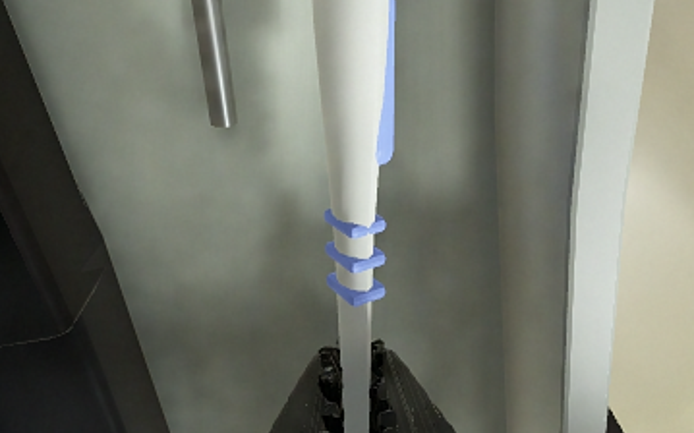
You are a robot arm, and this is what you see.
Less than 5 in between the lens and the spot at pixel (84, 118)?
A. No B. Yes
B. Yes
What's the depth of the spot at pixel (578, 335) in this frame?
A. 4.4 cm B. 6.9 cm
B. 6.9 cm
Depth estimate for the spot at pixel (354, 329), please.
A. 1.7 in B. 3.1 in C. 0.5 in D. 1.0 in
B. 3.1 in
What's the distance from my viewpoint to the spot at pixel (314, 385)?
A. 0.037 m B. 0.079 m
B. 0.079 m
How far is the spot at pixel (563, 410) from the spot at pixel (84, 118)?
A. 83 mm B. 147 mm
A. 83 mm
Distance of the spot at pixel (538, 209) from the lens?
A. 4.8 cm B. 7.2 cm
B. 7.2 cm
